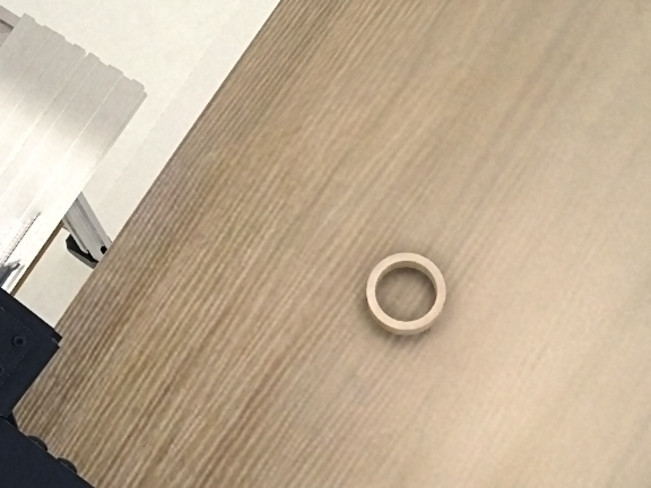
Prompt: How far is the light wooden ring @ <440, 282> from where the picture was taken, in cm? Just the number.
Response: 96.8

Prompt: From the camera, how far is the point at <356, 158>, in cm? Just the number.
Response: 100.0

Prompt: Depth to the point at <275, 84>, please. I need it in cm. Just the number.
Response: 101.1

Prompt: Tell me the distance from the camera to the point at <440, 132>. I need it in cm. Just the number.
Response: 100.3

Prompt: The light wooden ring @ <440, 282> is how far from the point at <408, 177>, in cm? Just the number.
Response: 6.4

Prompt: Estimate the camera's range to the point at <243, 75>. I need it in cm. Just the number.
Response: 101.3

Prompt: What's the distance to the point at <440, 315> from the camera position, in cm? Just the number.
Response: 97.9

Prompt: From where this photo was taken, how far away is the point at <227, 207>, in cm? Just the number.
Response: 99.6

